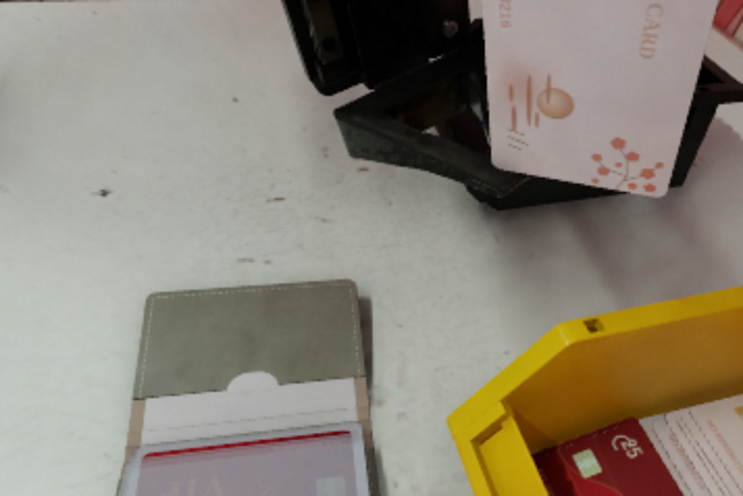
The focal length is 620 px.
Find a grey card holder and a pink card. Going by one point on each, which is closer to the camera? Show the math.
Grey card holder: pixel (277, 386), depth ≈ 28.6 cm
Pink card: pixel (587, 36), depth ≈ 15.1 cm
Compare the depths: 15.1 < 28.6
Closer: pink card
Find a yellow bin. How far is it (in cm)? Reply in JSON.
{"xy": [635, 367], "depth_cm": 25.3}
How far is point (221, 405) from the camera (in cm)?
27.8
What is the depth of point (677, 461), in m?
0.267
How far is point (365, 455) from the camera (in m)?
0.268
